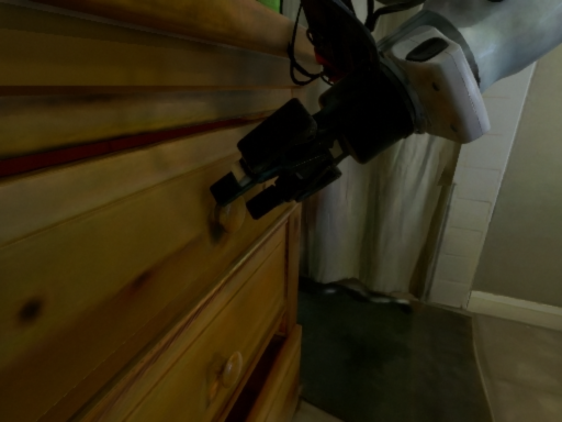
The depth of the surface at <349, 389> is 92 cm.
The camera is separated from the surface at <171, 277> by 27 cm.
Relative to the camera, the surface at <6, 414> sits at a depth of 16 cm.
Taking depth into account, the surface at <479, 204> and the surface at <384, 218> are 34 cm apart.
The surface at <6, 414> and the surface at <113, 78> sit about 19 cm from each other.
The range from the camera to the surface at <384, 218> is 109 cm.
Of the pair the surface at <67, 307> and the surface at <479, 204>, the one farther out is the surface at <479, 204>.
